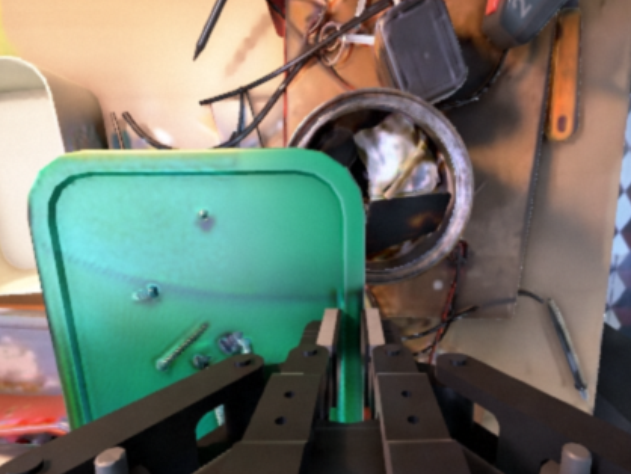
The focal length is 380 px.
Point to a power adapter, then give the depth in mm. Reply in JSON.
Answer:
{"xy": [412, 36], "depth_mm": 229}

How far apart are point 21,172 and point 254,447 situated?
15.57 inches

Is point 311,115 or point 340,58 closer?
point 311,115

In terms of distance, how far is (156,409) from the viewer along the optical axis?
90 mm

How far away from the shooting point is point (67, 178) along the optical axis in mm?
163

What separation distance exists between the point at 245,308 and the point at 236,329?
10 millimetres

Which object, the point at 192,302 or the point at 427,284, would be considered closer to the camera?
the point at 192,302

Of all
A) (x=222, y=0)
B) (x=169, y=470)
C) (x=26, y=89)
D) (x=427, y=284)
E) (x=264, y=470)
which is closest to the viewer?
(x=264, y=470)

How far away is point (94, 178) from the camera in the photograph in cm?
16.3

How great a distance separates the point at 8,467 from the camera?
74mm

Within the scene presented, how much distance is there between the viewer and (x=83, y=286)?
0.172 metres

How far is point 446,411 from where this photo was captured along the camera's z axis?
10.0cm

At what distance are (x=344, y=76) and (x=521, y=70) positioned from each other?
0.135 metres

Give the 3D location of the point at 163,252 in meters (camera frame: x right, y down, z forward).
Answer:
(-0.057, 0.007, 0.164)

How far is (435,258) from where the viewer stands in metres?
0.194

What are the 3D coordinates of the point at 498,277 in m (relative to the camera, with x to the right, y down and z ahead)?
(0.162, 0.036, 0.306)

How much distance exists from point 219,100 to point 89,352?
223 millimetres

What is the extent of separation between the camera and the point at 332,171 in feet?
0.474
